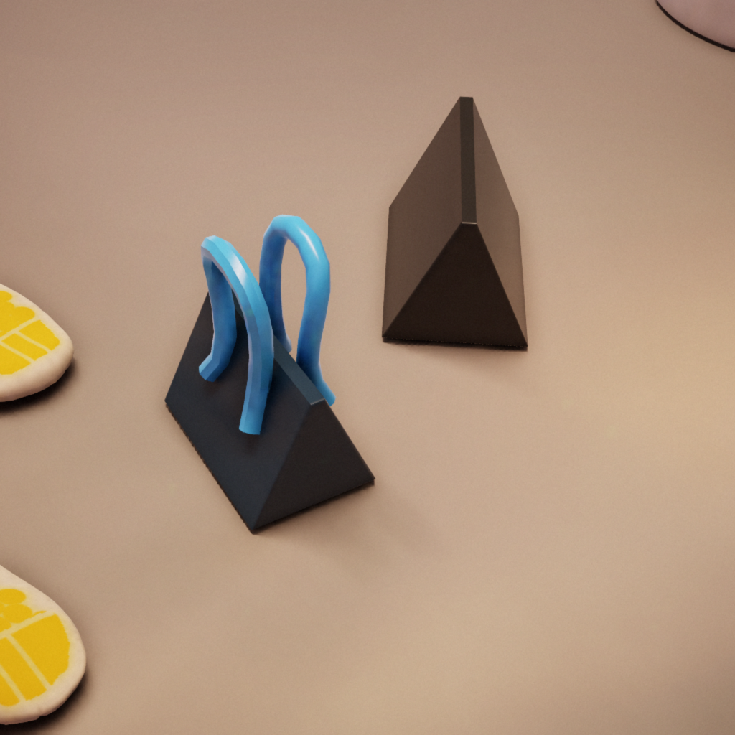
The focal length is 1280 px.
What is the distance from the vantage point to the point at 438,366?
0.901 feet

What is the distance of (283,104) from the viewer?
1.152 feet

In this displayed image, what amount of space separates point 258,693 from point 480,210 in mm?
110

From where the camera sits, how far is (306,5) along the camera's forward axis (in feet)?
1.295

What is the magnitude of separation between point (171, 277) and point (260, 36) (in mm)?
116

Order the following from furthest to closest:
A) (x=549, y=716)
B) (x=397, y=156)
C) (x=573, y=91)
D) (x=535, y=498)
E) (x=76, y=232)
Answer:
(x=573, y=91) > (x=397, y=156) > (x=76, y=232) > (x=535, y=498) > (x=549, y=716)

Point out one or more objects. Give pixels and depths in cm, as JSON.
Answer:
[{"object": "black triangular block", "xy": [453, 259], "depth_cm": 26.3}, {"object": "binder clip", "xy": [242, 339], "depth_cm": 24.0}]

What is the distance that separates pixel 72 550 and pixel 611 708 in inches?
3.92

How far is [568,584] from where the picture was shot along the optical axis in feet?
0.763

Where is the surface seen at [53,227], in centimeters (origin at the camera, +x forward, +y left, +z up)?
(30.5, 7.5, 3.3)

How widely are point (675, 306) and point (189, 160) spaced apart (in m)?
0.128

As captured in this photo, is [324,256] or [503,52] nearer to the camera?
[324,256]

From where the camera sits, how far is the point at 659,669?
220 millimetres

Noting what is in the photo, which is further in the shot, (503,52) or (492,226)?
(503,52)

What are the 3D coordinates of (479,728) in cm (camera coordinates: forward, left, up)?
(21.0, -1.8, -5.9)

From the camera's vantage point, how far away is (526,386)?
0.271m

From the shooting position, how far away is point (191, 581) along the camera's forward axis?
22.9 cm

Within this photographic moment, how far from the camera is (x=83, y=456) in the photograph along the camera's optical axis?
0.822ft
